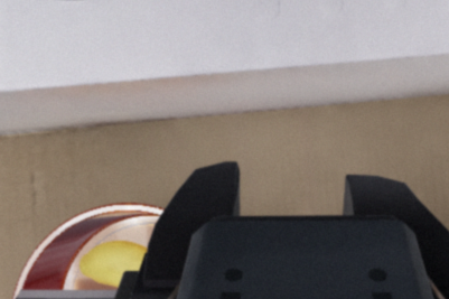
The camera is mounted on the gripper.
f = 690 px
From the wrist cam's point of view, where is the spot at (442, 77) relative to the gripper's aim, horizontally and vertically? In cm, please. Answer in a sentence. The lateral and vertical move bringing the gripper in line with the spot at (442, 77) is 5.2 cm to the right and 0.1 cm up.
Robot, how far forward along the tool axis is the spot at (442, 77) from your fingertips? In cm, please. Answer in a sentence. The remaining forward travel before the fingers are even with the spot at (442, 77) is 9.0 cm.
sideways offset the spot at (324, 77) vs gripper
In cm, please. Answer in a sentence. The left/right gap between the gripper fingers and the spot at (324, 77) measures 1.0 cm to the right.
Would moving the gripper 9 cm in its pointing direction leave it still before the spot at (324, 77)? No.
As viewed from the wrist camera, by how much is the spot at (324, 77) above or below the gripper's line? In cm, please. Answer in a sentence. On the wrist cam picture, the spot at (324, 77) is away from where the fingers aim, vertically, by 0.8 cm up.
